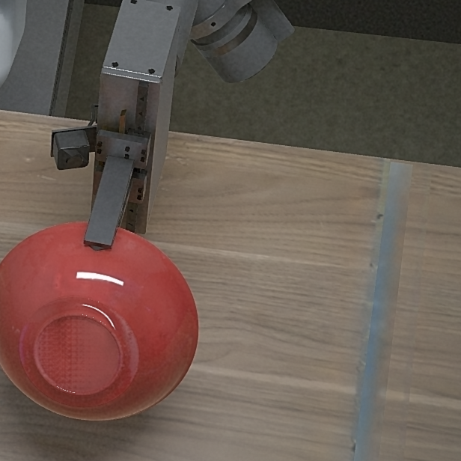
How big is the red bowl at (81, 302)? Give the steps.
Physical size ≈ 15.5 cm
Edge pixels: (15, 245), (166, 396)
Apparent size = √((166 − 15)² + (396 − 245)²) = 214 px
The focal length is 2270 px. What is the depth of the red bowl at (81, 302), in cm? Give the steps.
Distance from the camera = focal length × physical size ÷ apparent size = 2270 × 15.5 ÷ 214 = 164.4 cm
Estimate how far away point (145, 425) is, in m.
1.709
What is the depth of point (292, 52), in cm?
299.6
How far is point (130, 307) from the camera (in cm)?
160.2
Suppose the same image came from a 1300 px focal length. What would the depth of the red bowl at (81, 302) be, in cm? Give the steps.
Distance from the camera = focal length × physical size ÷ apparent size = 1300 × 15.5 ÷ 214 = 94.2 cm
